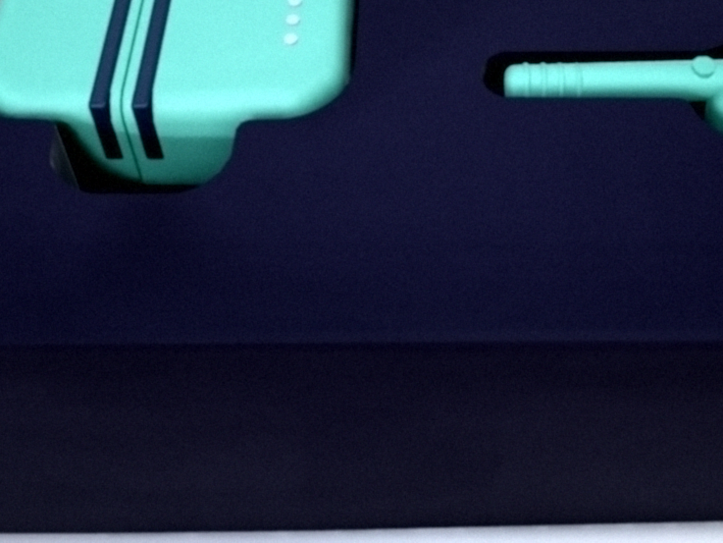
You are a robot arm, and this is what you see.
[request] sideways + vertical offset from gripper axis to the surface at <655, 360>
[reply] Right by 28mm, then down by 17mm
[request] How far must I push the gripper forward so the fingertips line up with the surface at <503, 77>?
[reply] 63mm
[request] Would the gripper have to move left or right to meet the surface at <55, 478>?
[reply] Left
